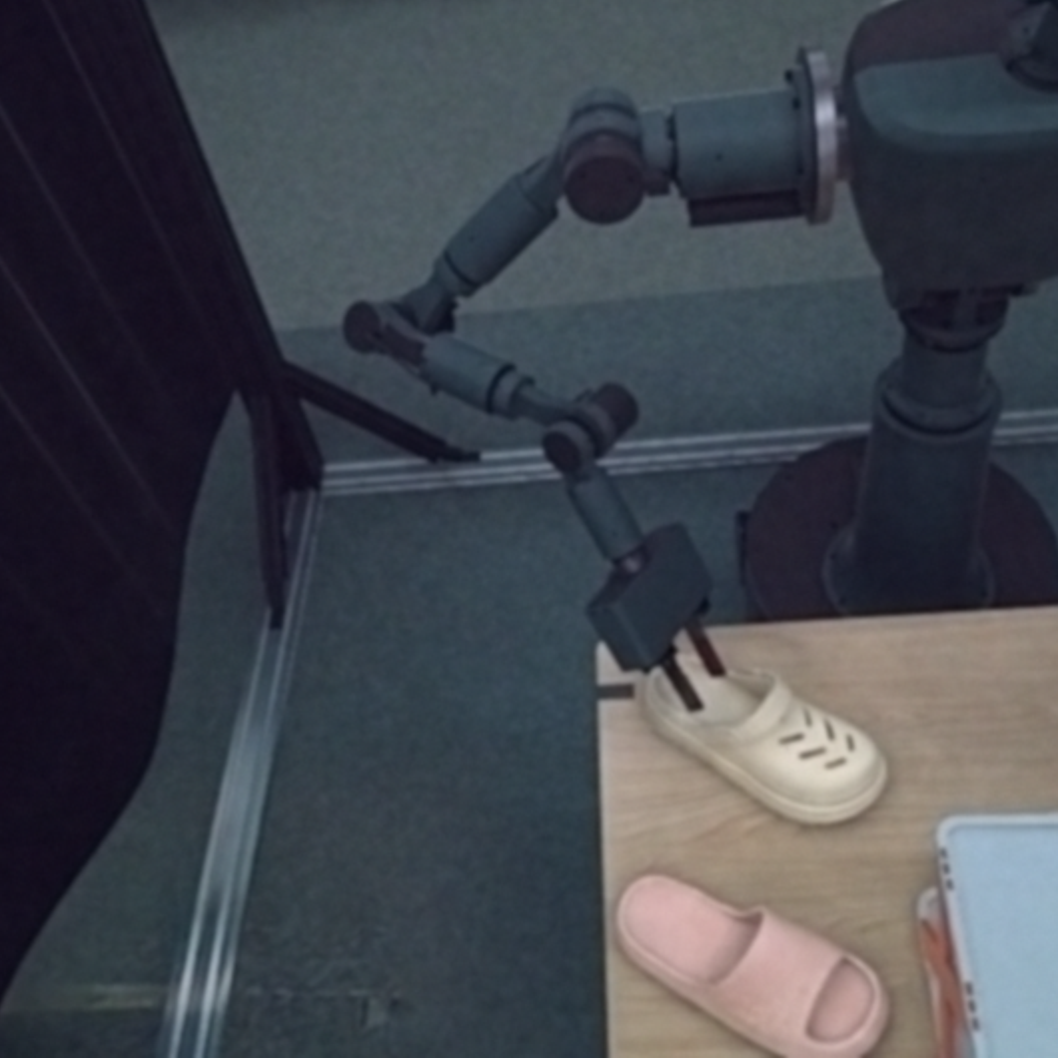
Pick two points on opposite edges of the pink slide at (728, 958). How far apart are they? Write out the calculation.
Real span ≈ 26.0 cm
Edge pixels: (619, 901), (878, 1036)
Apparent span = √((878 − 619)² + (1036 − 901)²) = 292 px
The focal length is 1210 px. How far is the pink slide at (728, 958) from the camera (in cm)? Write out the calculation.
Depth = focal length × real span ÷ apparent span = 1210 × 26.0 ÷ 292 = 107.7 cm
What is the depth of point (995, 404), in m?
1.53
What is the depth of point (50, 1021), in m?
1.85
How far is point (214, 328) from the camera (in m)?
2.15
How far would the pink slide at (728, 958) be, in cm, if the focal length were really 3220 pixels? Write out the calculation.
Depth = focal length × real span ÷ apparent span = 3220 × 26.0 ÷ 292 = 286.7 cm
